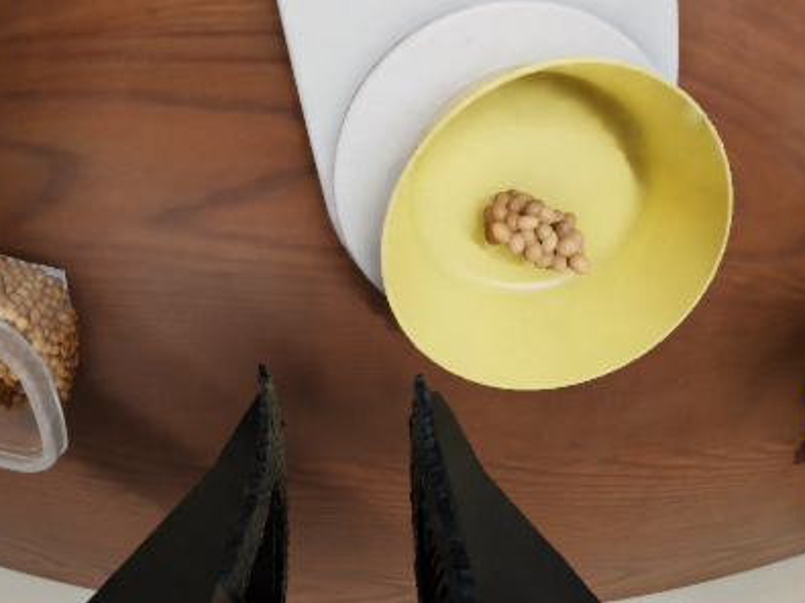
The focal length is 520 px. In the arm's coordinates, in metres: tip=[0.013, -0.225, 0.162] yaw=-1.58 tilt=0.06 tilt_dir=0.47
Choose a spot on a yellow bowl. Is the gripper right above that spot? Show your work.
Yellow bowl: at (665, 157)
Where the gripper would land: (348, 234)
Gap right in the picture ≈ 0.112 m
Gap up in the picture ≈ 0.048 m
Picture right, in the arm's axes = (cos(yaw), sin(yaw)) = (cos(-1.58), sin(-1.58)) = (-0.009, -1.000)
Picture up, in the arm's axes = (-sin(yaw), cos(yaw)) = (1.000, -0.009)
Move = gap right * picture right + gap up * picture up = 0.112 * (-0.009, -1.000) + 0.048 * (1.000, -0.009) = (0.047, -0.112) m
Goal = tip + move = (0.013, -0.225) + (0.047, -0.112) = (0.060, -0.337) m
Distance to move = sqrt(0.047^2 + (-0.112)^2) = 0.121 m
Lined up (within 0.02 m)? 0.121 >= 0.02, so no
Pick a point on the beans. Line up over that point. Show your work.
Beans: at (62, 361)
Where the gripper would land: (348, 234)
Gap right in the picture ≈ -0.152 m
Gap up in the picture ≈ -0.076 m
Picture right, in the arm's axes = (cos(yaw), sin(yaw)) = (cos(-1.58), sin(-1.58)) = (-0.009, -1.000)
Picture up, in the arm's axes = (-sin(yaw), cos(yaw)) = (1.000, -0.009)
Move = gap right * picture right + gap up * picture up = -0.152 * (-0.009, -1.000) + (-0.076) * (1.000, -0.009) = (-0.075, 0.153) m
Goal = tip + move = (0.013, -0.225) + (-0.075, 0.153) = (-0.062, -0.072) m
Distance to move = sqrt((-0.075)^2 + 0.153^2) = 0.170 m
Lined up to begin with (within 0.02 m)? 0.170 >= 0.02, so no
